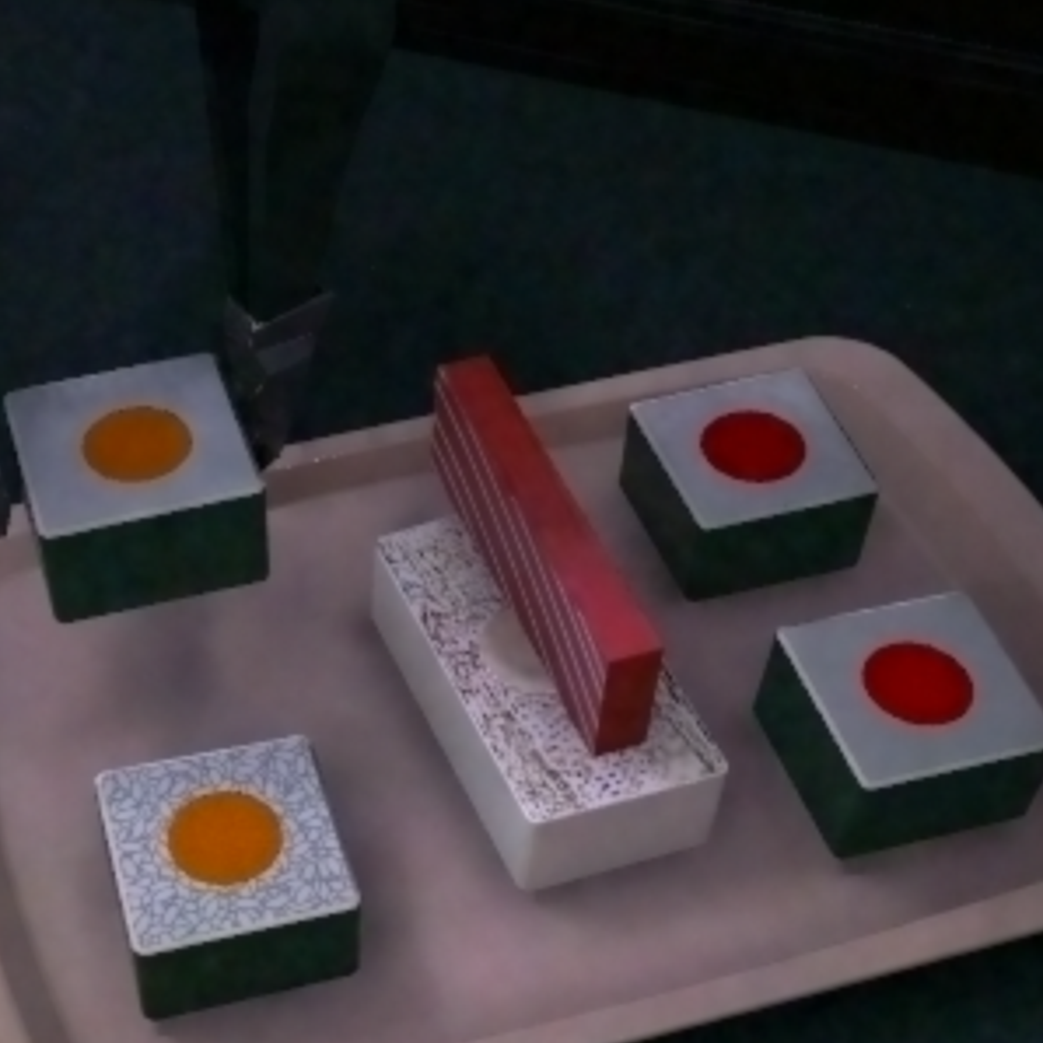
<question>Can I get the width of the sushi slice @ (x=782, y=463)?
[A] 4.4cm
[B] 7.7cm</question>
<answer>A</answer>
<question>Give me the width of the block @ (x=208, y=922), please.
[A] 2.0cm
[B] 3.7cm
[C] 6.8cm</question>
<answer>B</answer>
